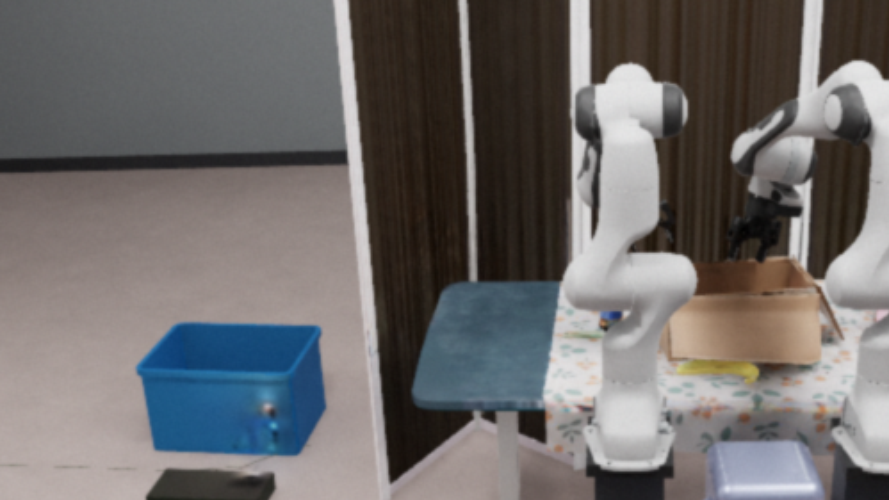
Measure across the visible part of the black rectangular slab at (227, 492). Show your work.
True size ≈ 36.4 cm
Edges: (149, 489), (270, 494)
Size in pixels = sqrt((270 - 149)^2 + (494 - 489)^2) = 121 px
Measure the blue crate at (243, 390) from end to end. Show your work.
True size ≈ 59.6 cm
Edges: (142, 386), (324, 391)
Size in pixels = sqrt((324 - 142)^2 + (391 - 386)^2) = 182 px
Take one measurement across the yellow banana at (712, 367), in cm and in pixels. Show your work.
True size ≈ 16.7 cm
Edges: (684, 364), (758, 374)
Size in pixels = sqrt((758 - 684)^2 + (374 - 364)^2) = 75 px
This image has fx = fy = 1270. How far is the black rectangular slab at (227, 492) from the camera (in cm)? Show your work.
Distance = focal length * true size / size in pixels = 1270 * 36.4 / 121 = 382.0 cm
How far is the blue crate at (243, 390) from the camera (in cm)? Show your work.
Distance = focal length * true size / size in pixels = 1270 * 59.6 / 182 = 415.9 cm
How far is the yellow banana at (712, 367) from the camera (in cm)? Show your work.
Distance = focal length * true size / size in pixels = 1270 * 16.7 / 75 = 282.8 cm
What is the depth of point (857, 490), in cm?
253.1
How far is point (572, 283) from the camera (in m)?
2.407
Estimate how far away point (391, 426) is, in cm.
378.8
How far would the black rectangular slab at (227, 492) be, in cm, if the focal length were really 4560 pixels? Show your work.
Distance = focal length * true size / size in pixels = 4560 * 36.4 / 121 = 1371.8 cm
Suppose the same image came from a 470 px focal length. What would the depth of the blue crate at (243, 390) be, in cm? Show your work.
Distance = focal length * true size / size in pixels = 470 * 59.6 / 182 = 153.9 cm
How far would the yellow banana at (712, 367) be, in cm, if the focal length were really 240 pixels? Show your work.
Distance = focal length * true size / size in pixels = 240 * 16.7 / 75 = 53.4 cm
